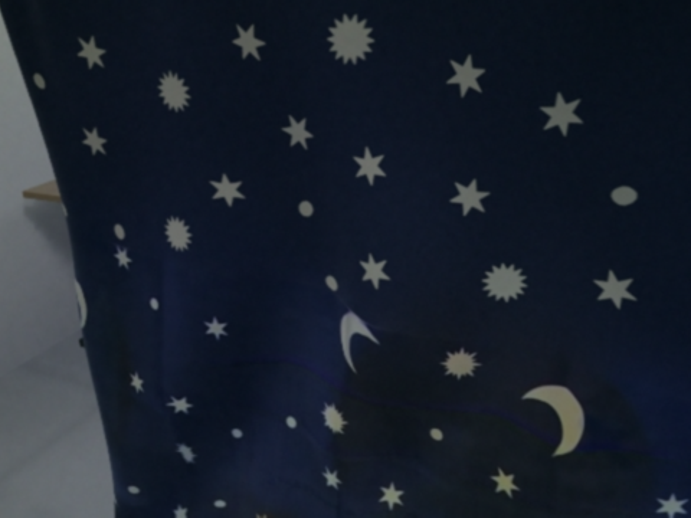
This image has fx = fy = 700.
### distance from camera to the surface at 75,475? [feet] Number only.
7.5

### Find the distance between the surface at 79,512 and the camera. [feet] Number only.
6.9

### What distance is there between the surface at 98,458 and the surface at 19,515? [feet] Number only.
1.0

